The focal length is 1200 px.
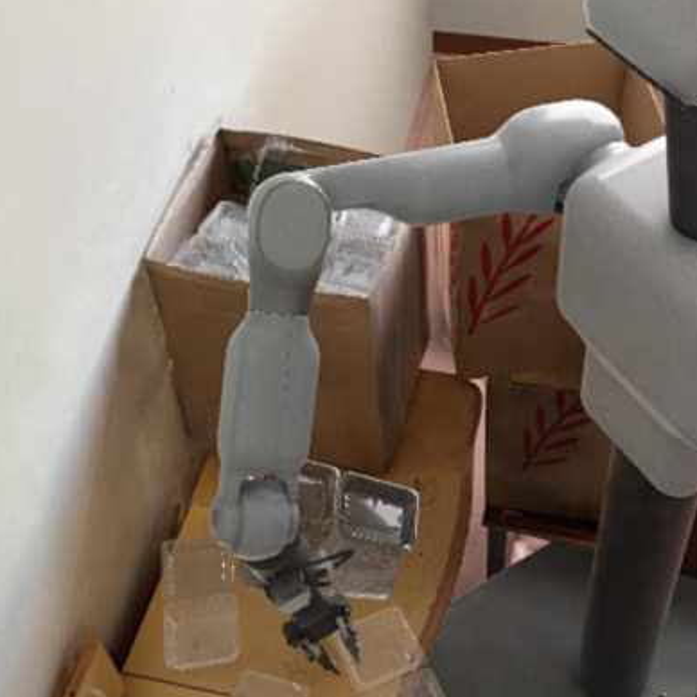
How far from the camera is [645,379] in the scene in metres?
1.322

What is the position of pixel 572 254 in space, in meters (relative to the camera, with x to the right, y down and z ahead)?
(0.253, -0.107, 1.347)

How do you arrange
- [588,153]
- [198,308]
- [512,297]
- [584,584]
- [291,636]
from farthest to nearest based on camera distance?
[584,584] → [512,297] → [198,308] → [291,636] → [588,153]

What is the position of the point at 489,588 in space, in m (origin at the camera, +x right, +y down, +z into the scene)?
(0.265, 0.452, 2.230)

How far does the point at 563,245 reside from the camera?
1362 millimetres

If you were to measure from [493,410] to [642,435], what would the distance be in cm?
55.2

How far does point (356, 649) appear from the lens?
1574 mm

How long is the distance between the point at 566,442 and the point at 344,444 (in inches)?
16.57

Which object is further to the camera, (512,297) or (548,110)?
(512,297)

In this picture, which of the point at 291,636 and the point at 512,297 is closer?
the point at 291,636

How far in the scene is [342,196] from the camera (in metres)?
1.375

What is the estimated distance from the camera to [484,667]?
2128 millimetres

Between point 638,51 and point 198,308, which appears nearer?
point 638,51

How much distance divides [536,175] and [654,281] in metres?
0.212

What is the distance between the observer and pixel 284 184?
1.315 m

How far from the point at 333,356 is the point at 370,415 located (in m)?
0.127

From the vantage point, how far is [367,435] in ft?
5.781

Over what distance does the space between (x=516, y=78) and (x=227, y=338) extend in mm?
618

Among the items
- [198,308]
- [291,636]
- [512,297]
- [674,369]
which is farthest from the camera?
[512,297]

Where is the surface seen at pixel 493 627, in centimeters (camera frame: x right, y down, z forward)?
(26.6, 51.4, 217.7)

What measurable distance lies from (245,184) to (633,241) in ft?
2.529

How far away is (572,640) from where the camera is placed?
2.147 m

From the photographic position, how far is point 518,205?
4.579ft
